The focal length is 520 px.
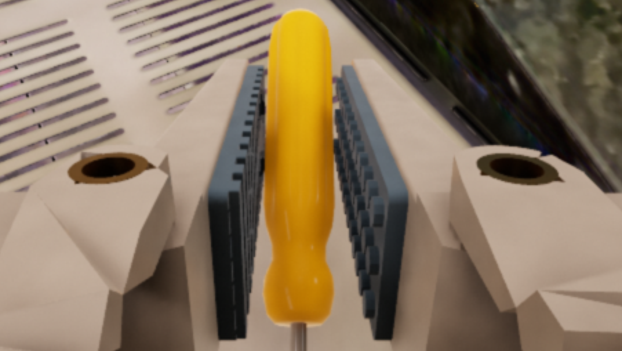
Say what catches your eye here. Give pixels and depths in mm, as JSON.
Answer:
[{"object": "yellow screwdriver", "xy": [306, 283], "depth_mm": 87}]

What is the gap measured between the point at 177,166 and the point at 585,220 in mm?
37

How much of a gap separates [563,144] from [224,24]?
0.176 metres

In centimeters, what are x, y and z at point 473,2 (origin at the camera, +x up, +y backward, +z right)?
(10.1, -31.7, 9.5)

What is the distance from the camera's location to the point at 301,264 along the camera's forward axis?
0.291 ft

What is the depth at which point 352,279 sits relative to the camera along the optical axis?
141 millimetres

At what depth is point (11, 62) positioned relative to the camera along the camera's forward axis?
185 millimetres

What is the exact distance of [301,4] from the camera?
0.680ft

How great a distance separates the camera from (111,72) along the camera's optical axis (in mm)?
183

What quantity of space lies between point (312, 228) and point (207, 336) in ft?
0.145

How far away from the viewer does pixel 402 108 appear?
0.073 meters

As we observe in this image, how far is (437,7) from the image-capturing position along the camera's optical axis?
360mm

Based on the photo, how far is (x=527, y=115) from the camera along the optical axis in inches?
11.44

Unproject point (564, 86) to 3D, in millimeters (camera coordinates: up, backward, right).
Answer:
(44, -274, 128)

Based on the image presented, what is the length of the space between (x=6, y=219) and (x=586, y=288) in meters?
0.042
